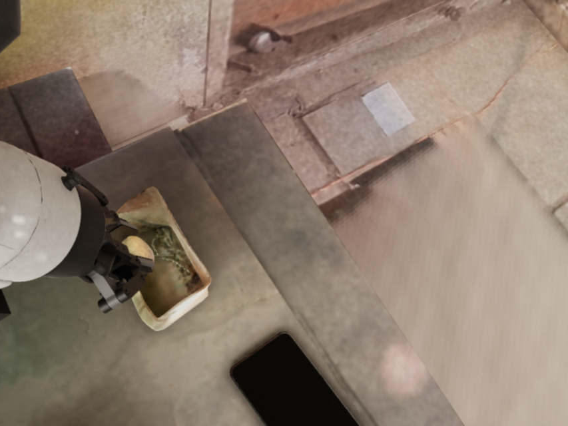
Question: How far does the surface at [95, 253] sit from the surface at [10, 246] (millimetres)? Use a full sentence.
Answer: The surface at [10, 246] and the surface at [95, 253] sit about 98 millimeters from each other.

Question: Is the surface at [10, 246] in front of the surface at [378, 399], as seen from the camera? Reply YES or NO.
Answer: YES

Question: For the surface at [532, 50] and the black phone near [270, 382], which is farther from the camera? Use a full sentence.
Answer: Measured from the camera, the farther of the surface at [532, 50] and the black phone near [270, 382] is the surface at [532, 50].

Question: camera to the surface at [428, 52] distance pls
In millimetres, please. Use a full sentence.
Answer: The camera sees the surface at [428, 52] at a depth of 1992 millimeters.

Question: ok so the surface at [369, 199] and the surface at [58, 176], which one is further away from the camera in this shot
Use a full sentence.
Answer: In this photo, of the surface at [369, 199] and the surface at [58, 176], the more distant one is the surface at [369, 199].

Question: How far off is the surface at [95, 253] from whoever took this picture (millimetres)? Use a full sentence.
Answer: The surface at [95, 253] sits 465 millimeters from the camera.

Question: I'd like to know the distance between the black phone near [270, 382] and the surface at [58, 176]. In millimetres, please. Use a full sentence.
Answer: The distance of the black phone near [270, 382] from the surface at [58, 176] is about 340 millimeters.

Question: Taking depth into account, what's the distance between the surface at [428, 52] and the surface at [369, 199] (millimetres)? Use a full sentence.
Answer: Taking depth into account, the surface at [428, 52] and the surface at [369, 199] are 594 millimeters apart.

